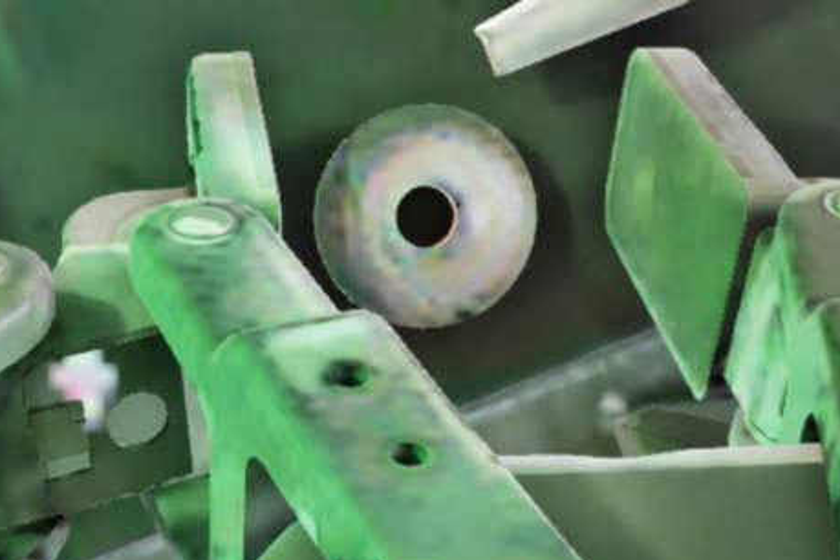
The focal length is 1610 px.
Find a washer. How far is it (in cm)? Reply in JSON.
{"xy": [489, 207], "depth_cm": 17.8}
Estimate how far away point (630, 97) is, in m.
0.17
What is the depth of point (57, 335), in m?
0.13
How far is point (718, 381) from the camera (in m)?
0.15
